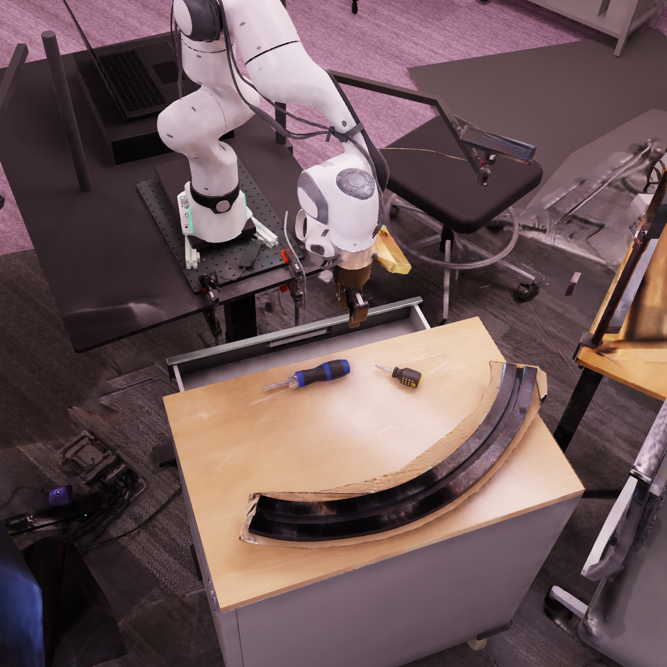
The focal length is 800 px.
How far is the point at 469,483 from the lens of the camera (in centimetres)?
141.6

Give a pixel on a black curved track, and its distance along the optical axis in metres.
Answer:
[479,453], 1.468 metres

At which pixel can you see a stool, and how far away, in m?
(469,210), 2.540 m

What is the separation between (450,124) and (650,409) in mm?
1326

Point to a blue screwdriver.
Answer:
(300, 376)

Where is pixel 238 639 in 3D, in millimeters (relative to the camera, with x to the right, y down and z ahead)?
(-175, 563, 1462)

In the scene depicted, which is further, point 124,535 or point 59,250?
point 124,535

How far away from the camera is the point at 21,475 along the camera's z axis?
8.058 feet

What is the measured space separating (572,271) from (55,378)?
6.467ft

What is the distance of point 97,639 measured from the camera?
201.8cm

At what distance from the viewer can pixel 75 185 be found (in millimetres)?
2186

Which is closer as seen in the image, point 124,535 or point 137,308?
point 137,308

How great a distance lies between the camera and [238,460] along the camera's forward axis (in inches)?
59.61

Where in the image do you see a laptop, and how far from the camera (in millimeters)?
(124, 74), 2365 millimeters

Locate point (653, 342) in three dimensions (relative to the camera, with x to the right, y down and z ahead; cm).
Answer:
(78.7, 2.2, 195.7)

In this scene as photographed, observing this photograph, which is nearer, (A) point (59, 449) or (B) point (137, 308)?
(B) point (137, 308)

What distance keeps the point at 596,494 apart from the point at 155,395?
146.5 centimetres

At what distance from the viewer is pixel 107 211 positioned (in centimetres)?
212.7

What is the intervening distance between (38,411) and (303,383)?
1357 mm

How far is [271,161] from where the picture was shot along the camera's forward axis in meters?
2.290

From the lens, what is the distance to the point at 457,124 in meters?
1.990
